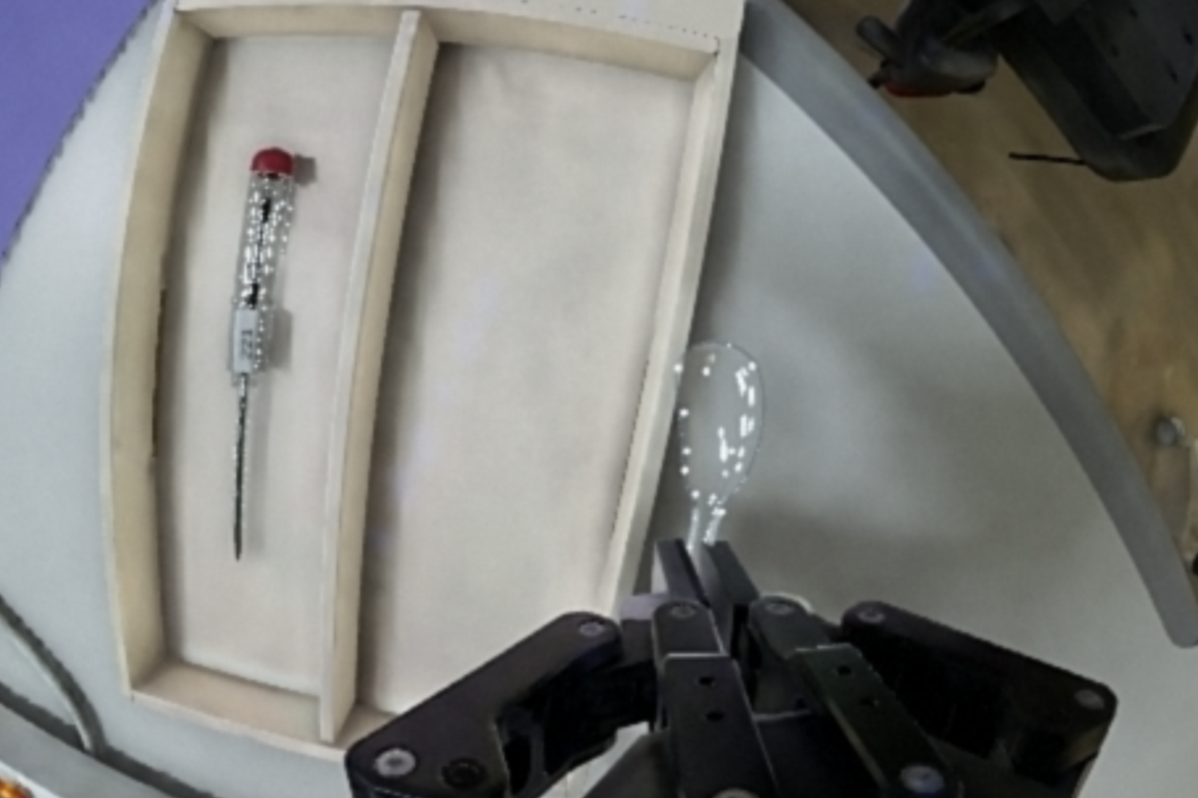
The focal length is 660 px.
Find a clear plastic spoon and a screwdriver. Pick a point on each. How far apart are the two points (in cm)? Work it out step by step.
Clear plastic spoon: at (734, 442), depth ~ 15.9 cm
Screwdriver: at (258, 255), depth ~ 18.5 cm
Difference in the image plane ~ 14.9 cm
Depth difference = 18.5 - 15.9 = 2.6 cm
Total distance = sqrt(difference in the image plane**2 + depth difference**2) = sqrt(14.9**2 + 2.6**2) = 15.1 cm
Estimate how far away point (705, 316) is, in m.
0.209
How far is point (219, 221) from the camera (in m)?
0.196
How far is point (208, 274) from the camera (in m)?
0.200
